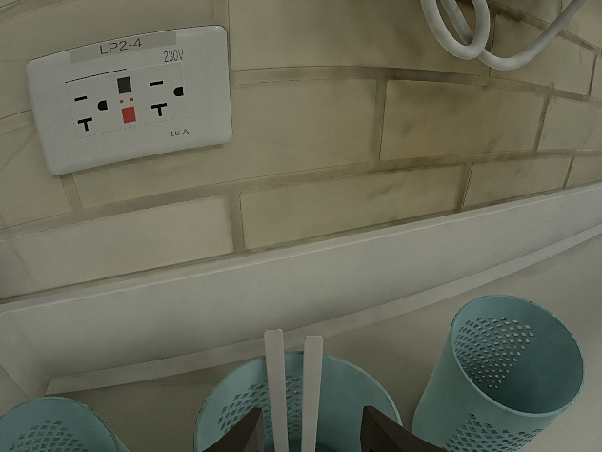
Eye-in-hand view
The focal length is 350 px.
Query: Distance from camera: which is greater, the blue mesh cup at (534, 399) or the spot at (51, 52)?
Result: the blue mesh cup at (534, 399)
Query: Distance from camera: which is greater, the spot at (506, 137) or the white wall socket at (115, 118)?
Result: the spot at (506, 137)
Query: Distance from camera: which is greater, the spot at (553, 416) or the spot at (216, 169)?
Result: the spot at (216, 169)
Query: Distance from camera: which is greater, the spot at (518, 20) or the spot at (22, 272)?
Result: the spot at (518, 20)
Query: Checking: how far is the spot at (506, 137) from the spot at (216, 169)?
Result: roughly 10.7 in
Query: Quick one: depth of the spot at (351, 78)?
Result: roughly 8.6 in
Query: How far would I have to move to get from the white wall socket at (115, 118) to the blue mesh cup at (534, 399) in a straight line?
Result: roughly 12.9 in
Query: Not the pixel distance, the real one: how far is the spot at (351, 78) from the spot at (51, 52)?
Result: roughly 7.4 in
